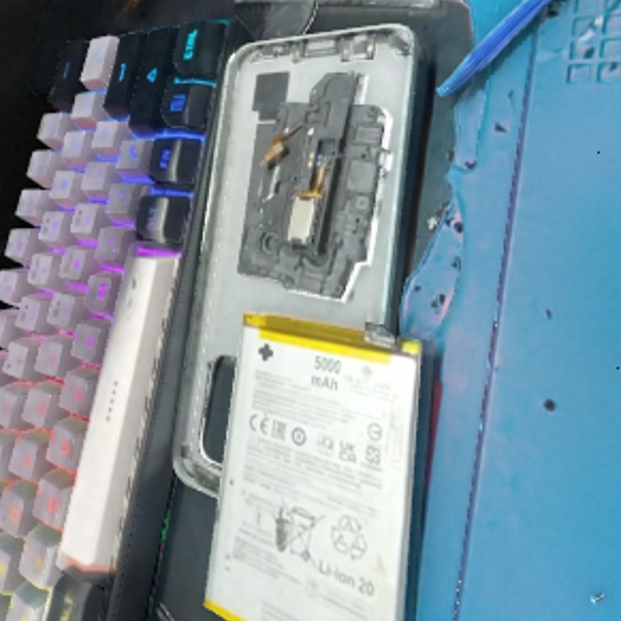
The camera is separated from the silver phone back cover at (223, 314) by 7.7 in.
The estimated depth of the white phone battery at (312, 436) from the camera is 6.6 in.
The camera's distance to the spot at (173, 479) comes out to 8.3 in.
